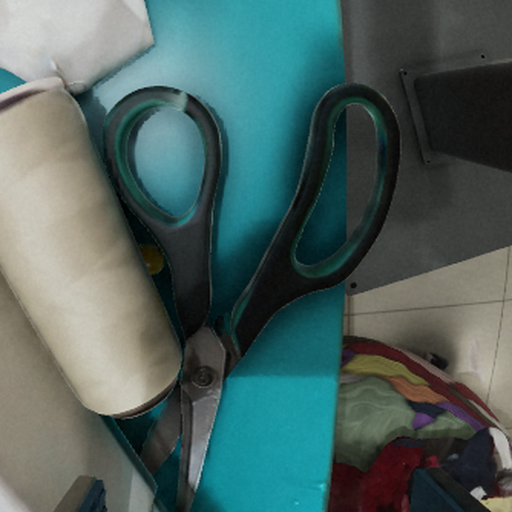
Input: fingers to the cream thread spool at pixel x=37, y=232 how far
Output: About 0.114 m.
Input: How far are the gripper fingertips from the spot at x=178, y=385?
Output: Around 0.092 m, I'd say.
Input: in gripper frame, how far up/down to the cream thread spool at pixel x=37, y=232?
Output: It's 0.083 m up in the gripper's frame.
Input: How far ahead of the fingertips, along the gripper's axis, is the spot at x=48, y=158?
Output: Roughly 0.020 m.
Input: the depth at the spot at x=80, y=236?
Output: It's about 0.158 m away.
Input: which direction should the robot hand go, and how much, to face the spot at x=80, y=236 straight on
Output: Move 0.060 m left and 0.082 m up.
